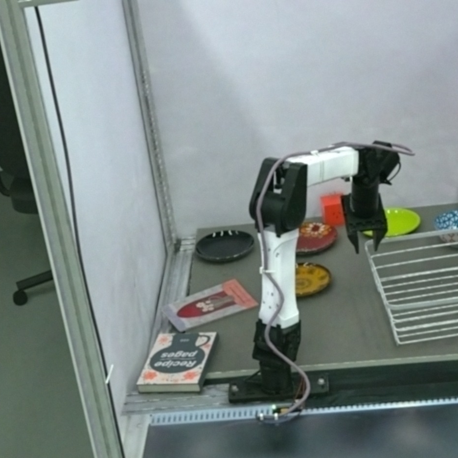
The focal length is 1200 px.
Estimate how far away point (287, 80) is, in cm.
291.6
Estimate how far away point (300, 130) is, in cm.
297.7
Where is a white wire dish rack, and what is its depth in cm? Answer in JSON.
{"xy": [438, 303], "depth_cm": 240.7}
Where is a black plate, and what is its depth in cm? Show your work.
Location: (230, 241)
Endpoints: (195, 245), (254, 245)
Apparent size = 254 − 195 = 59 px
Real size ≈ 15.3 cm
Distance from the camera = focal length × real size / apparent size = 1200 × 15.3 / 59 = 311.2 cm
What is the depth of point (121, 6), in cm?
282.4
